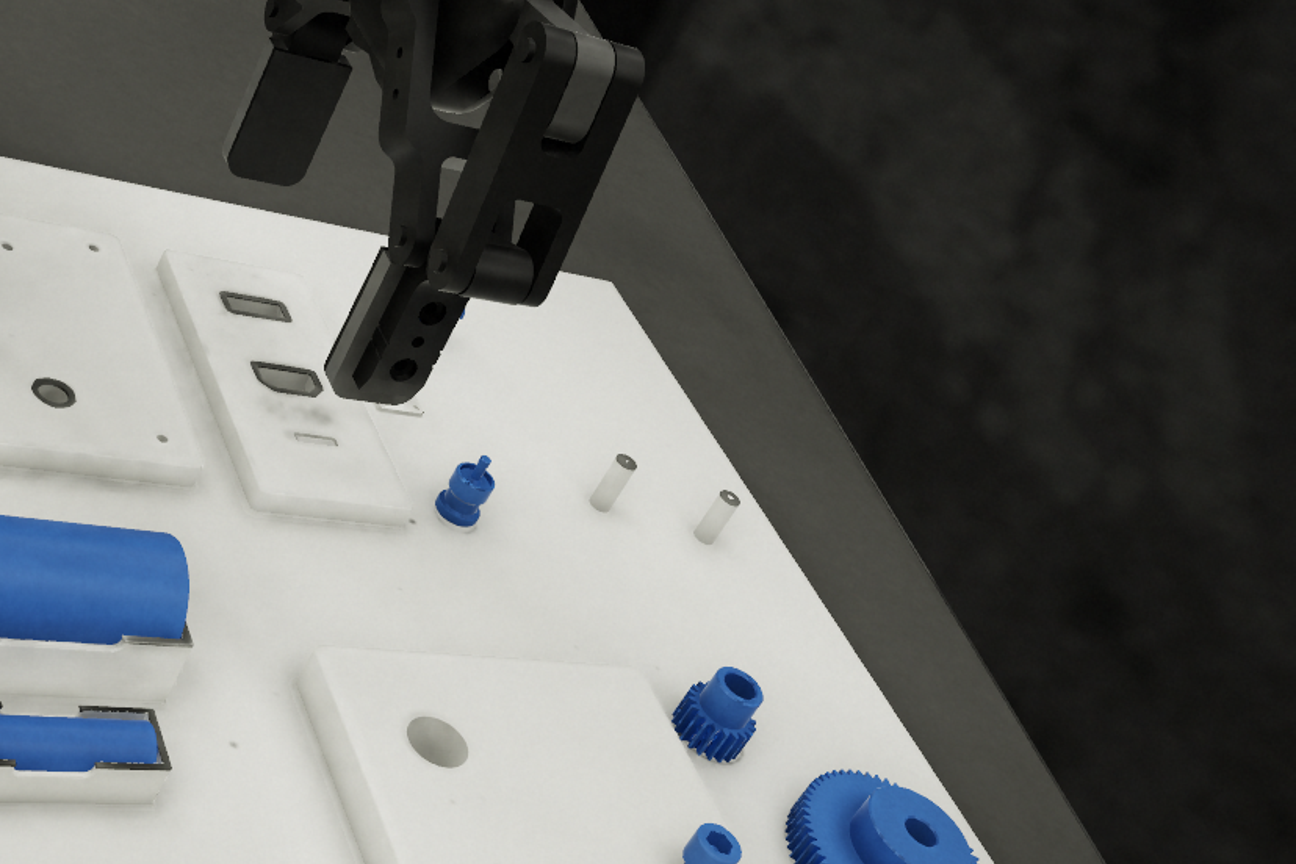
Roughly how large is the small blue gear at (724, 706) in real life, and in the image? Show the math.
Real size ≈ 2.6 cm
Edge pixels: (695, 748), (748, 674)
Size in the image = √((748 - 695)² + (748 - 674)²) = 91 px
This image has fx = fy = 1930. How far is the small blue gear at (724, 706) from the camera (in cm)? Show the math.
Depth = focal length × real size / size in the image = 1930 × 2.6 / 91 = 55.1 cm
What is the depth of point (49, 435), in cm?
51.4
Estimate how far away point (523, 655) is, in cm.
54.9
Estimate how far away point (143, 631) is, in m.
0.45
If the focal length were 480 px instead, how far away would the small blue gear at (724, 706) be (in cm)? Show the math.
Depth = focal length × real size / size in the image = 480 × 2.6 / 91 = 13.7 cm
